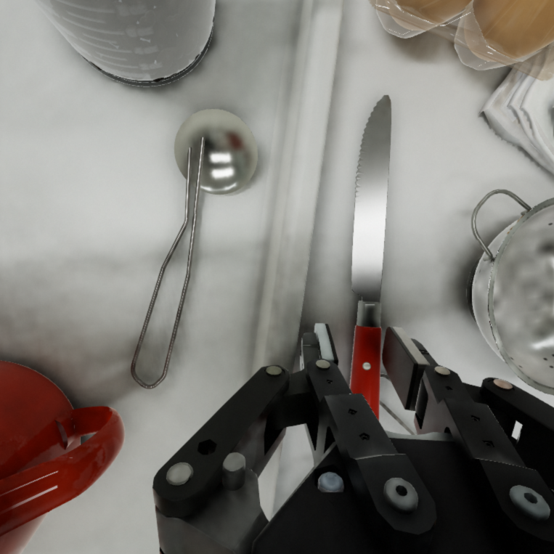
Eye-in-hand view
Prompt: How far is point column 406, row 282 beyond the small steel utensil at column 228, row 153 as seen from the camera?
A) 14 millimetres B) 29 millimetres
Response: B) 29 millimetres

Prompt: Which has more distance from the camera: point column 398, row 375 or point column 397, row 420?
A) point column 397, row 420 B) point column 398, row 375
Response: A) point column 397, row 420

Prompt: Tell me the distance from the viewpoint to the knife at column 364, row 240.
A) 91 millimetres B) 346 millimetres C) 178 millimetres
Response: C) 178 millimetres

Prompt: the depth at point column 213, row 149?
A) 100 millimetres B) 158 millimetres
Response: B) 158 millimetres

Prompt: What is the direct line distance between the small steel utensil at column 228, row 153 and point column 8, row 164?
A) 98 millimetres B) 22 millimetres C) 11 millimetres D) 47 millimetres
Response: A) 98 millimetres

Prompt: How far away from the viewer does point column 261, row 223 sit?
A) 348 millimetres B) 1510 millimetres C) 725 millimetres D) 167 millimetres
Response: D) 167 millimetres

